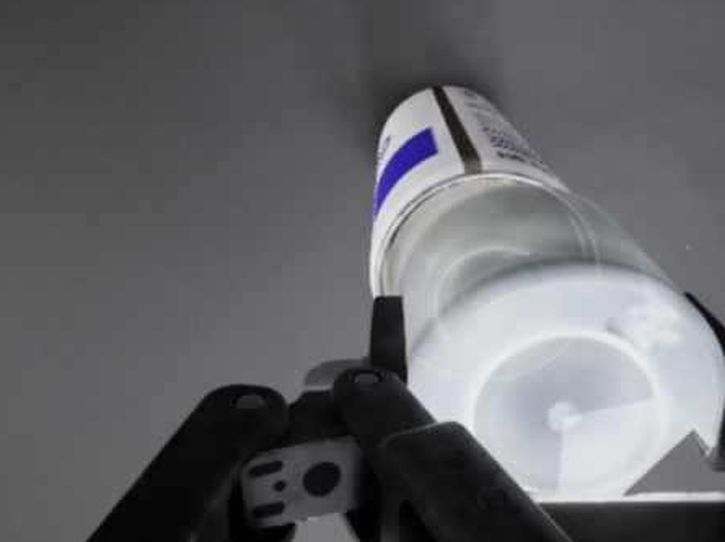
The camera sees pixel <188, 358> at a depth of 38.9 cm.
The vector from pixel <30, 489> to pixel <569, 59> has a length of 36.9 cm.
Seen from the camera, pixel <390, 241> lies at a depth of 19.2 cm.
